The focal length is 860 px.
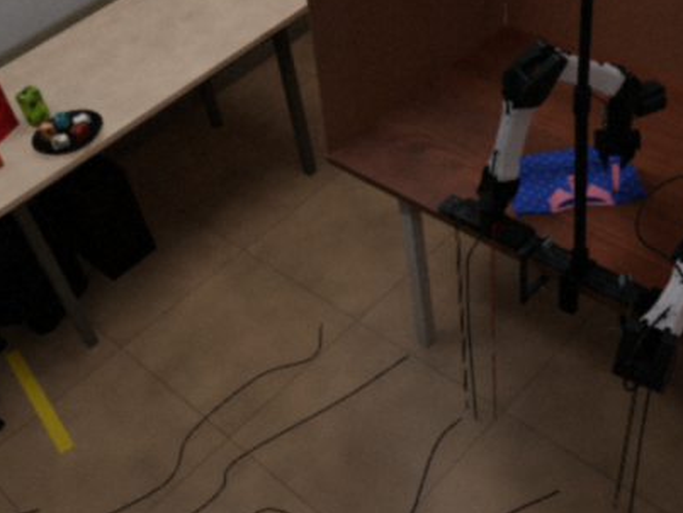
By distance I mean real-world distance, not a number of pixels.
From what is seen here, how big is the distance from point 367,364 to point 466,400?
34.5 cm

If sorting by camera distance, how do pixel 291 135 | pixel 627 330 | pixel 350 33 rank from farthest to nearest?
pixel 291 135
pixel 350 33
pixel 627 330

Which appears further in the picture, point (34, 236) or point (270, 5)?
point (270, 5)

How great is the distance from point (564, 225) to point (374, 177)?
0.52 m

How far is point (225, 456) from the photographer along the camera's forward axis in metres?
2.65

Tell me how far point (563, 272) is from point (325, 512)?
3.370 ft

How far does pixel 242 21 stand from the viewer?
10.022ft

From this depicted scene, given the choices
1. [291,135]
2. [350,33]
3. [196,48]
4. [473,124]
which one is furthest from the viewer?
[291,135]

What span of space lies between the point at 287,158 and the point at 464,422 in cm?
151.1

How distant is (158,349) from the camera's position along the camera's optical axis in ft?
9.86

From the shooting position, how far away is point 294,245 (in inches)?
128.97

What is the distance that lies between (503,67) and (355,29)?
55.5 centimetres

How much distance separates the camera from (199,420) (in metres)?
2.76

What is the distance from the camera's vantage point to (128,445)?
2.73 meters

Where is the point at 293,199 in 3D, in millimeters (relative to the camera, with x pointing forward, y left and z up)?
(3468, 196, 230)

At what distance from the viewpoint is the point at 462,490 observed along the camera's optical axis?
2.46m

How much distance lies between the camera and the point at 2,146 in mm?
2723

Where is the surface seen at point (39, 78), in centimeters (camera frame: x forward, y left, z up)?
(299.4, 106.9, 63.0)

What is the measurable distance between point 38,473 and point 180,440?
47.0 cm

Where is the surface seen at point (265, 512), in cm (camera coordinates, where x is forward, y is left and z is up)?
(249.8, 22.0, -74.2)

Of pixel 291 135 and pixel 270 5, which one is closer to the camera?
pixel 270 5

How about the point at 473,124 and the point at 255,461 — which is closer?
the point at 473,124

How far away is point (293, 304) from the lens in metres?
3.06
